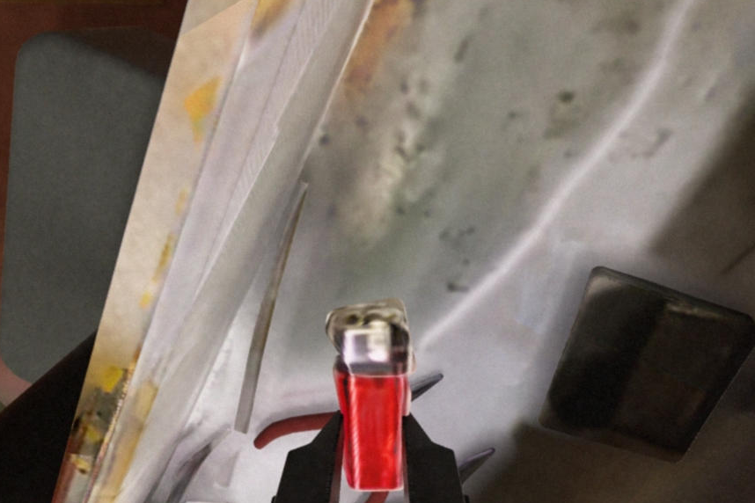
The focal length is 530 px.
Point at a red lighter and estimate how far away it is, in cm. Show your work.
Location: (364, 386)
Edges: (338, 400), (410, 391)
Size in pixels = √((410 - 338)² + (400 - 391)²) = 73 px
Real size ≈ 2.3 cm
Depth = focal length · real size / size in pixels = 530 · 2.3 / 73 = 16.7 cm
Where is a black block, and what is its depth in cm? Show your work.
Location: (640, 340)
Edges: (566, 343), (721, 396)
Size in pixels = √((721 - 566)² + (396 - 343)²) = 164 px
Real size ≈ 6.7 cm
Depth = focal length · real size / size in pixels = 530 · 6.7 / 164 = 21.7 cm
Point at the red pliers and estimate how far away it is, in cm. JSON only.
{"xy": [278, 426], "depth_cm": 30.7}
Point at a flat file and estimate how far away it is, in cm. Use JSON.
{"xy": [266, 311], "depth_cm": 28.3}
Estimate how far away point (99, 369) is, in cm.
21.6
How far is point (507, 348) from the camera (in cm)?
25.9
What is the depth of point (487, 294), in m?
0.25
